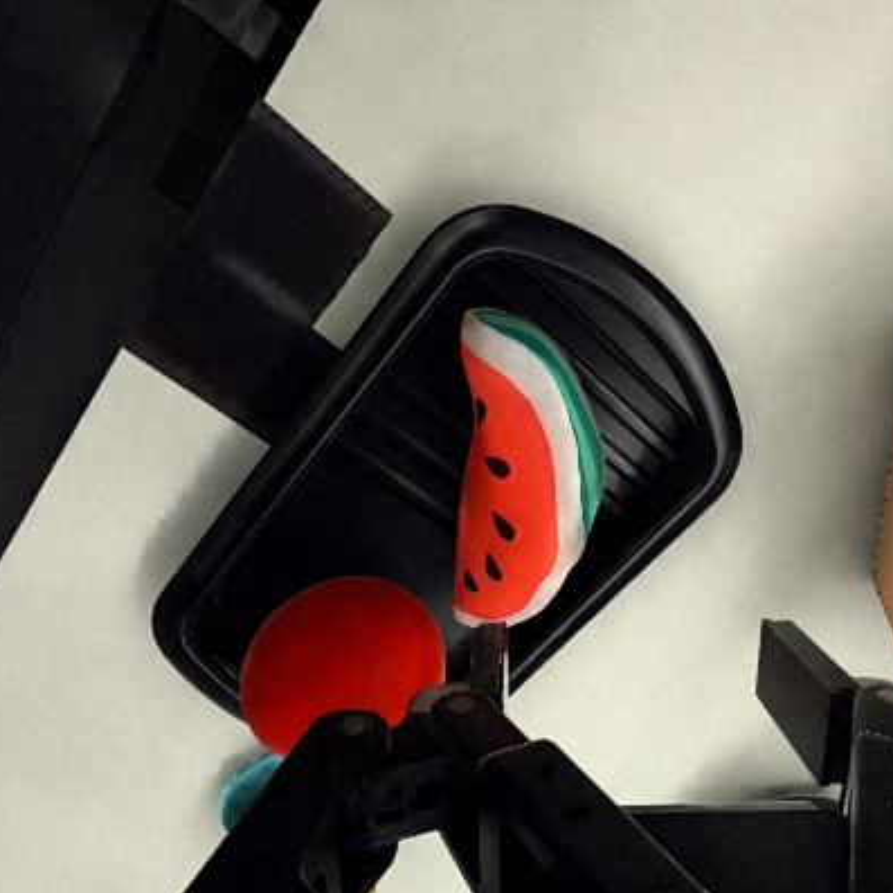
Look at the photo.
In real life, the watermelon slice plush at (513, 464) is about 114 millimetres long.
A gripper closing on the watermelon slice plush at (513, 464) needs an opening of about 53 millimetres.
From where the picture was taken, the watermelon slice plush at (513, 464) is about 235 millimetres away.
